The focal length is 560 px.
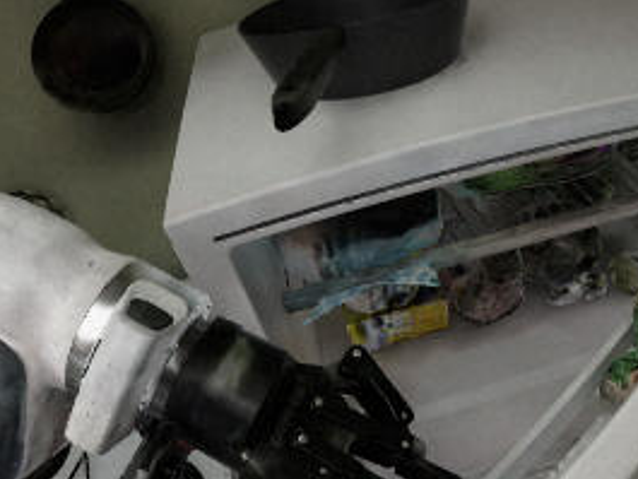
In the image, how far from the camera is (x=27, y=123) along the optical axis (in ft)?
3.59

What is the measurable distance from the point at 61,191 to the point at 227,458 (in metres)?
1.10

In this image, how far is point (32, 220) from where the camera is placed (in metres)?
0.29

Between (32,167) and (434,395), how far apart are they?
3.225ft

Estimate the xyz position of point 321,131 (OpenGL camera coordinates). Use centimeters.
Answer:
(0.2, 9.6, -48.9)

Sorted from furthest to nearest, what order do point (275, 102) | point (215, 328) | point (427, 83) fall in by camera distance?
point (427, 83) → point (275, 102) → point (215, 328)

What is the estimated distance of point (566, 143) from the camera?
43.8cm

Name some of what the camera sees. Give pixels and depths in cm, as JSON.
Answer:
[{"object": "frying pan", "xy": [393, 49], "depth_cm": 48.0}, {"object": "yellow box", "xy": [393, 326], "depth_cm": 91.0}]

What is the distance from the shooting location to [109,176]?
3.944 ft

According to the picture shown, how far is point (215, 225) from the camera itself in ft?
1.44

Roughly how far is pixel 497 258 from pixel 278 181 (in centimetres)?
54.8

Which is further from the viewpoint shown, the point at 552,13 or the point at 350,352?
the point at 552,13

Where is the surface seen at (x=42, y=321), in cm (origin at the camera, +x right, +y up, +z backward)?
(-14.5, -3.9, -26.5)

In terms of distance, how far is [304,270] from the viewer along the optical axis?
0.68m

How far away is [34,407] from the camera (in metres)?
0.27

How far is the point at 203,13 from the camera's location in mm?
1037

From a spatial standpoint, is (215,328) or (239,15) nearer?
(215,328)

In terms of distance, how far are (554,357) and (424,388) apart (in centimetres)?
21.7
